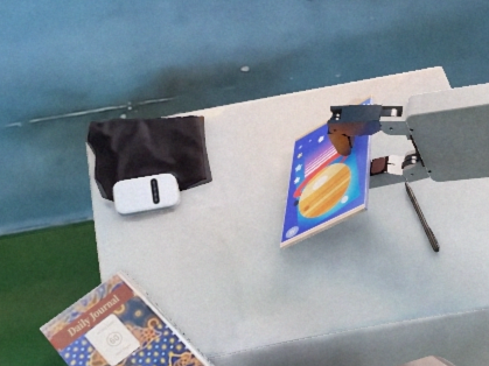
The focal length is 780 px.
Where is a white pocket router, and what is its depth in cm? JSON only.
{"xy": [162, 192], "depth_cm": 129.3}
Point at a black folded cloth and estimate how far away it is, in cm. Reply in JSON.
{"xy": [114, 148], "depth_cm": 135.9}
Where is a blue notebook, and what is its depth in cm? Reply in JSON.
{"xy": [329, 198], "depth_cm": 114.8}
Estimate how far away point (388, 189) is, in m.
1.282
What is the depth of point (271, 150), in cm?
134.8
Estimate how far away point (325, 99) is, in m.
1.407
